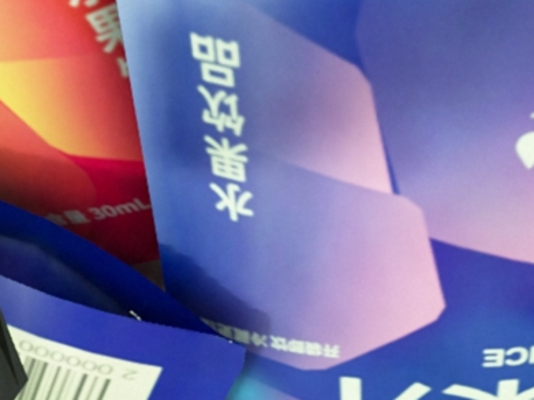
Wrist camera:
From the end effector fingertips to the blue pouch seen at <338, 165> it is 19 millimeters.
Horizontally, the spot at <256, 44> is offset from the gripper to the left.
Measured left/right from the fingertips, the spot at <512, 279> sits 13 millimeters right.
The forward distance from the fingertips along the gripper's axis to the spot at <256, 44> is 19 millimeters.
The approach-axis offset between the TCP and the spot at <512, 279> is 16 millimeters.
